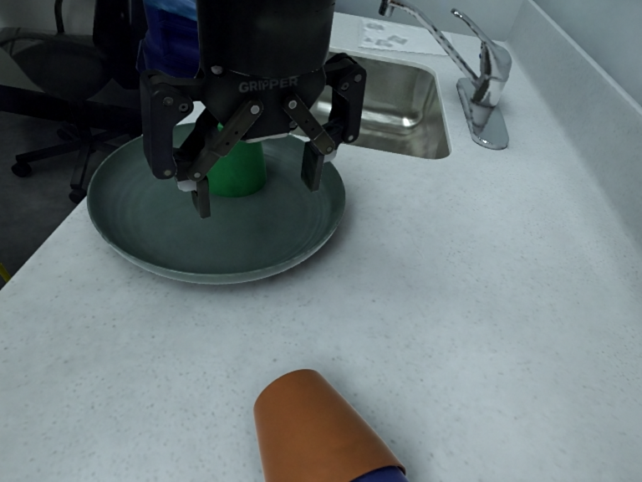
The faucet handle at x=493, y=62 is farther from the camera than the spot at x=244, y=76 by 39.2 centimeters.
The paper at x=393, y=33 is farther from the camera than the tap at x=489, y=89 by 30.3 centimeters.
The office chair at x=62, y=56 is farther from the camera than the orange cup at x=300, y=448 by 129.7 centimeters.
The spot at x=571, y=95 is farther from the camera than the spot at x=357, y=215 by 22.3 centimeters.
